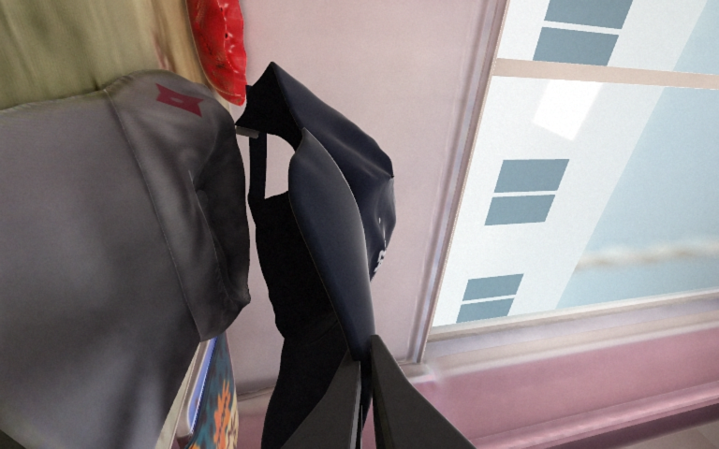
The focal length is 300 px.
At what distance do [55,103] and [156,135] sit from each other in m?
0.04

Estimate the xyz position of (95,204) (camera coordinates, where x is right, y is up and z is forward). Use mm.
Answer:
(-92, 7, 104)

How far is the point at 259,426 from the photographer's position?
0.81m

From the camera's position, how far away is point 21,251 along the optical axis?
0.254ft

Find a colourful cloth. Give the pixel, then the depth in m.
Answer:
(224,424), 0.597 m

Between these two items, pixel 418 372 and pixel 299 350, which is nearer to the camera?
pixel 299 350

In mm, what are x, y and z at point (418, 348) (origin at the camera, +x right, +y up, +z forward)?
(181, -385, 929)

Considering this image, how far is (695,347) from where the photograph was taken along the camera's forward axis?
44.87 inches

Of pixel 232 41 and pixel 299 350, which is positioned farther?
pixel 232 41

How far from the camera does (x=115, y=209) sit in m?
0.11

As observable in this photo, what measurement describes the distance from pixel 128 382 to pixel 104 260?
4.0 cm

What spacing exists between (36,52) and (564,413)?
1.31 meters

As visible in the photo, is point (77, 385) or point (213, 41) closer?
point (77, 385)

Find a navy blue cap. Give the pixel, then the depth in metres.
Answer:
(327, 208), 0.112 metres

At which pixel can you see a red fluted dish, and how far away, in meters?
[222,67], 0.335 meters

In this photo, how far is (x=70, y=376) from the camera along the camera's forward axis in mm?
77

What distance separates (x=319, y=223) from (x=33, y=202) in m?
0.08

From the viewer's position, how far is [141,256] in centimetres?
11.7

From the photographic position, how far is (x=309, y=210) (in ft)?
0.32

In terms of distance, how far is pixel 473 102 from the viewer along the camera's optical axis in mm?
588
